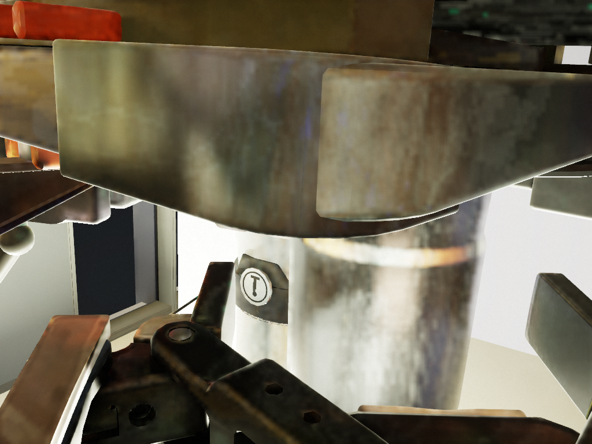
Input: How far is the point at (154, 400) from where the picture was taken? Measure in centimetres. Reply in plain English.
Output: Looking through the camera, the point at (154, 400) is about 10.9 centimetres away.
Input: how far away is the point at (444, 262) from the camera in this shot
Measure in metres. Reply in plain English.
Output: From the lens, the point at (444, 262) is about 0.135 metres away.
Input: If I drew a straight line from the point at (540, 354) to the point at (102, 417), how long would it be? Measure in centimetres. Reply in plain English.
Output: A string stretched from the point at (540, 354) to the point at (102, 417) would measure 11.5 centimetres.
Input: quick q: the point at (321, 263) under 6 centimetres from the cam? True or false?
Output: false
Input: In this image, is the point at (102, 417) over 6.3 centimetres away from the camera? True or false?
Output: true
